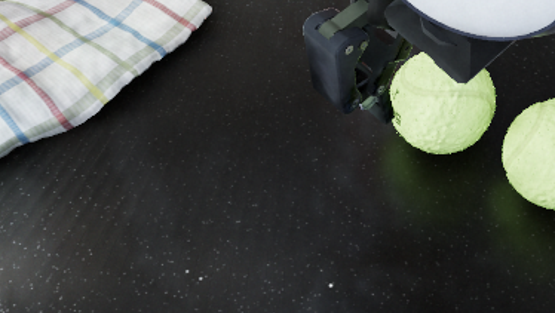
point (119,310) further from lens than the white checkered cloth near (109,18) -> No
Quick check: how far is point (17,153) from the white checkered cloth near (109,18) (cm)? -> 12.8
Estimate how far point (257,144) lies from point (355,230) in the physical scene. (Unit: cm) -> 9.5
